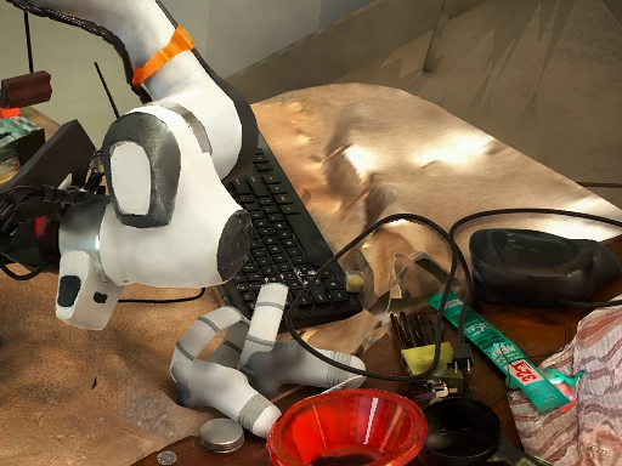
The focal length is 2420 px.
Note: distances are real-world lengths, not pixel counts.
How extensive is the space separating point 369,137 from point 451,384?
480 mm

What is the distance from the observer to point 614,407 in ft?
7.638

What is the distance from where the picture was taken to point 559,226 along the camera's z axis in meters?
2.676

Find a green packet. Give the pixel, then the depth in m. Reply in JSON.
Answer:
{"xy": [529, 371], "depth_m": 2.428}

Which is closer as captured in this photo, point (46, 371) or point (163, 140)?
point (163, 140)

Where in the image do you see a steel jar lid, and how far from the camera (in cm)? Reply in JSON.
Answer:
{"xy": [219, 430], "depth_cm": 236.9}

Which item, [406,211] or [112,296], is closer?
[112,296]

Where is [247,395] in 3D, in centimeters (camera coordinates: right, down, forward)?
(-6.3, 16.0, 238.1)

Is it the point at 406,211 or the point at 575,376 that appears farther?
the point at 406,211

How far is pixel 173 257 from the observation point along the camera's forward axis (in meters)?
2.270

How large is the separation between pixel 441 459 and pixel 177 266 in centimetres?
31.0

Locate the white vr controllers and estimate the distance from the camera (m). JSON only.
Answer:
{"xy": [224, 380], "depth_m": 2.382}

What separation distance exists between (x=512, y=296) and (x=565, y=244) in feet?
0.267

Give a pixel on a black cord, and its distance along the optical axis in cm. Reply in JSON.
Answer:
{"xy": [467, 361], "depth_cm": 242.3}

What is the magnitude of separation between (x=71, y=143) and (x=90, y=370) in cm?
25.5

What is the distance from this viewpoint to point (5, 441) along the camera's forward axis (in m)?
2.373

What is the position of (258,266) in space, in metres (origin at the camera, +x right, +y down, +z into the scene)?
(-0.057, 0.036, 2.593)

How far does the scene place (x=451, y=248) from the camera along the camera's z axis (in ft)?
8.556

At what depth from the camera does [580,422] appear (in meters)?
2.338

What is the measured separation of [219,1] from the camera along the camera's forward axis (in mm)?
4304

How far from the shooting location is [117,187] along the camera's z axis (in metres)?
2.265
